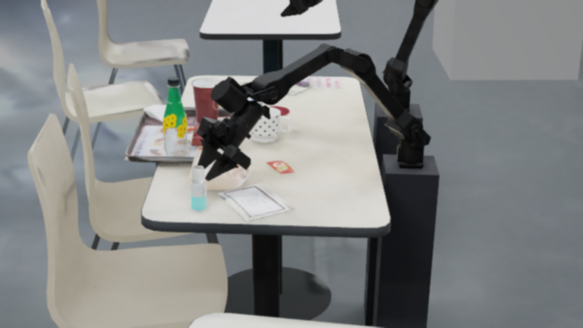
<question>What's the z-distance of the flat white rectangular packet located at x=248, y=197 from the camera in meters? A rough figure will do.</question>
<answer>2.3</answer>
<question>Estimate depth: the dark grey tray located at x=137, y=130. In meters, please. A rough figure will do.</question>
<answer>2.7</answer>
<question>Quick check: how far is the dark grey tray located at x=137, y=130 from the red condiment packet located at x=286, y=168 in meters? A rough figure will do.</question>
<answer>0.5</answer>
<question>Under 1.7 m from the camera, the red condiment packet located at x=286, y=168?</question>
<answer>no</answer>
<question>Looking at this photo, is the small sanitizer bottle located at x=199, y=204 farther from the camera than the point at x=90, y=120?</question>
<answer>no</answer>
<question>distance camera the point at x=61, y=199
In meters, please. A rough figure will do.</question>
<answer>2.5</answer>
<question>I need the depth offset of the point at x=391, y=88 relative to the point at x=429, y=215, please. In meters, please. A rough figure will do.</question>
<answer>0.4</answer>
